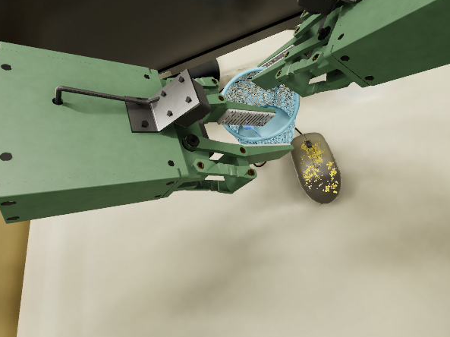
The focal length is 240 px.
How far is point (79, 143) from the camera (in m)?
0.13
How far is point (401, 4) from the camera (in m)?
0.11
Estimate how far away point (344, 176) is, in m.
0.38
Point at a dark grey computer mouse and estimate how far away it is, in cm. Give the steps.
Pixel: (316, 193)
Opposite edges: (303, 134), (329, 202)
Apparent span = sqrt((329 - 303)^2 + (202 - 134)^2) = 73 px
True span: about 11.5 cm
Distance from the camera = focal length * true span / apparent span = 240 * 11.5 / 73 = 37.8 cm
